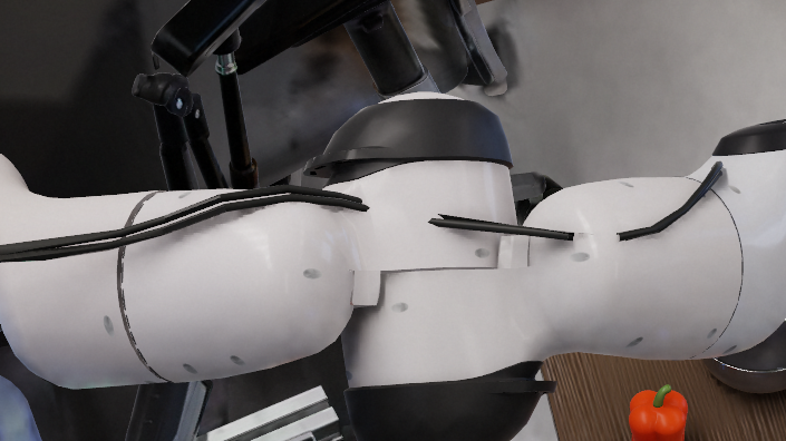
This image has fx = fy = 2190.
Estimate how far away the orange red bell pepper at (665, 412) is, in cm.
176.7
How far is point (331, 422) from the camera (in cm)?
168.3
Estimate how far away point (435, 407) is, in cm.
123.1
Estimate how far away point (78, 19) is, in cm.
241.7
